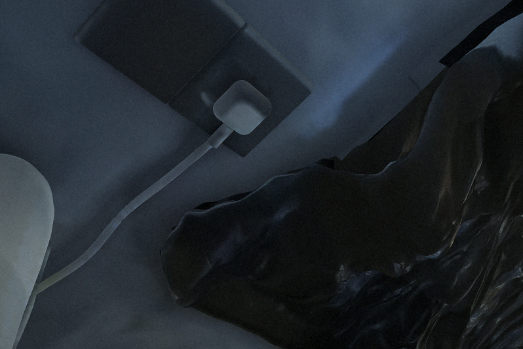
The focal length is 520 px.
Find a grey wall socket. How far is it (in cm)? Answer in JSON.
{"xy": [169, 55], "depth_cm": 40.7}
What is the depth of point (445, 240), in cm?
51.3
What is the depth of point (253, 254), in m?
0.54
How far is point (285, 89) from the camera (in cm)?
45.8
